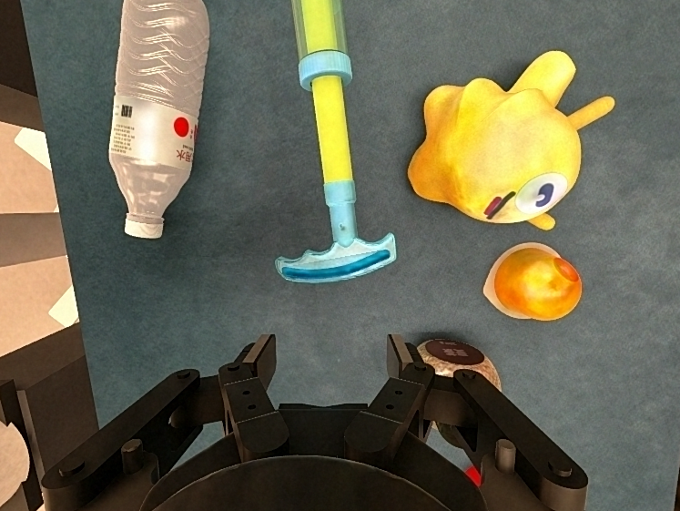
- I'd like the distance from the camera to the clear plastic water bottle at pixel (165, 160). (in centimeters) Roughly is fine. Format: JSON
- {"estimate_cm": 29}
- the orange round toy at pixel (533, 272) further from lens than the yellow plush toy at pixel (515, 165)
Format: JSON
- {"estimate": true}
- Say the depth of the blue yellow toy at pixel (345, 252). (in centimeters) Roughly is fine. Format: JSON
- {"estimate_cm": 20}
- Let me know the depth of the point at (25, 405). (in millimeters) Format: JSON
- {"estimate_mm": 392}
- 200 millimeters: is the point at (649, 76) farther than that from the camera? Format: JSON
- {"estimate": true}
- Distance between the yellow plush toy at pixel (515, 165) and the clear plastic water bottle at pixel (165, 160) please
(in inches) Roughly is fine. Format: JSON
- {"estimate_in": 12}
